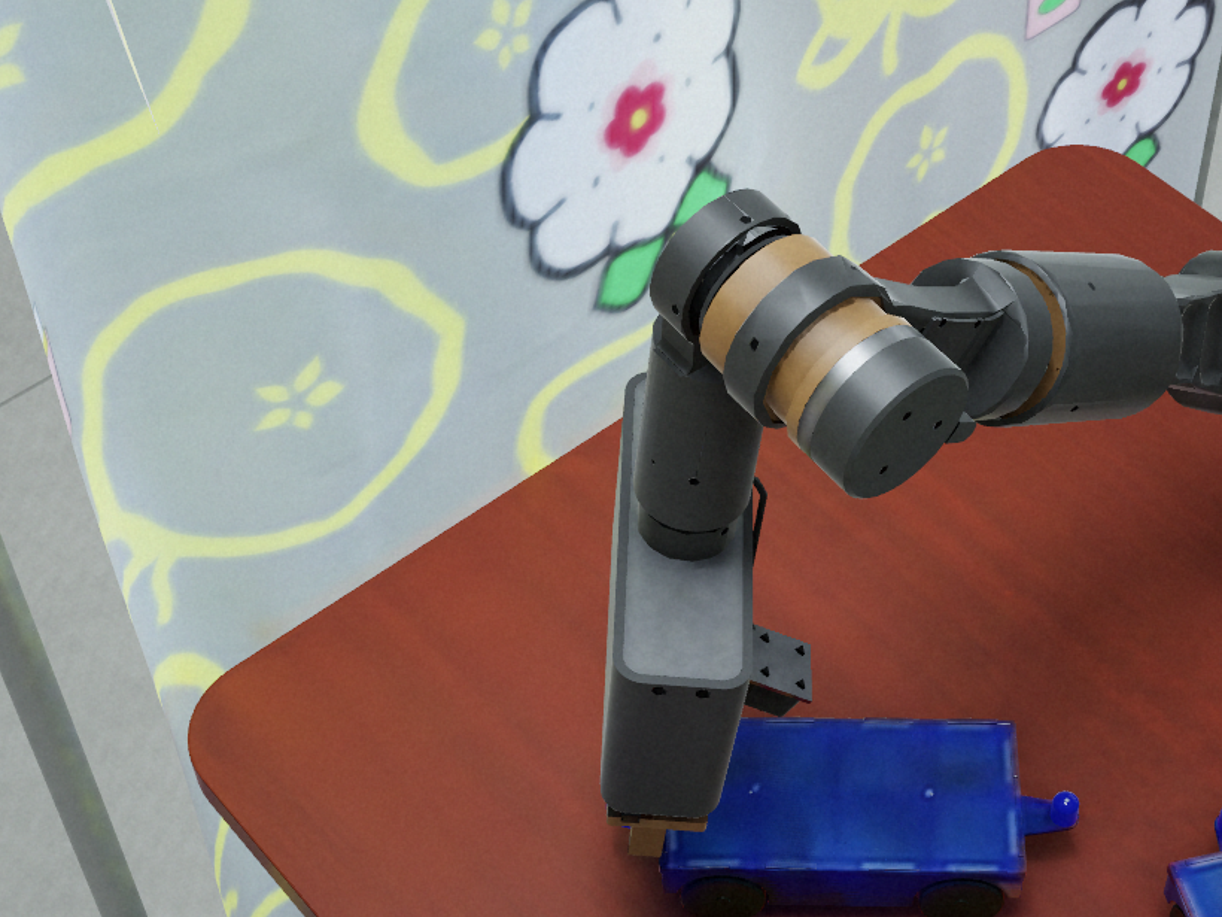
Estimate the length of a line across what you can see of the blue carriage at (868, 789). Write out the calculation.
Physical span ≈ 8.0 cm
Endpoints: (867, 906), (870, 717)
Span in the image = √((870 − 867)² + (906 − 717)²) = 189 px
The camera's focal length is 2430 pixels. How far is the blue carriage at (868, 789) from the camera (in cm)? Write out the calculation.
Depth = focal length × physical span / span in the image = 2430 × 8.0 / 189 = 102.9 cm
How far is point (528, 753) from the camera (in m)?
1.080
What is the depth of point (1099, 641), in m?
1.108
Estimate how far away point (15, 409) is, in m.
2.220
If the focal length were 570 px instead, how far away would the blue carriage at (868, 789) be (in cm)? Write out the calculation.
Depth = focal length × physical span / span in the image = 570 × 8.0 / 189 = 24.1 cm
